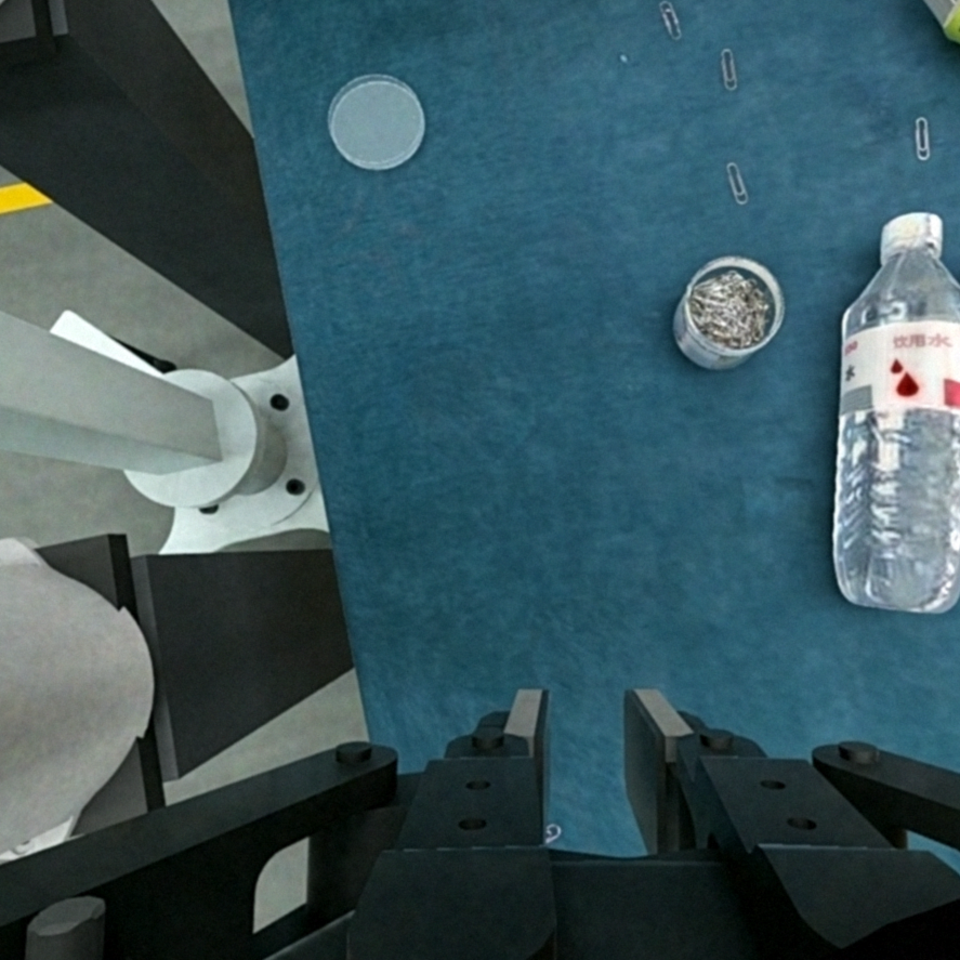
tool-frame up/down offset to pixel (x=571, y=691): 0.05 m down.
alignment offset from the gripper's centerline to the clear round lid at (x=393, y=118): 0.11 m to the left and 0.33 m up.
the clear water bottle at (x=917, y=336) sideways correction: 0.19 m to the right.
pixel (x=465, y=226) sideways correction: 0.06 m to the left.
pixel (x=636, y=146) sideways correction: 0.05 m to the right.
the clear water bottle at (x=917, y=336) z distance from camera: 0.34 m.
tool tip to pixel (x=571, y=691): 0.27 m.
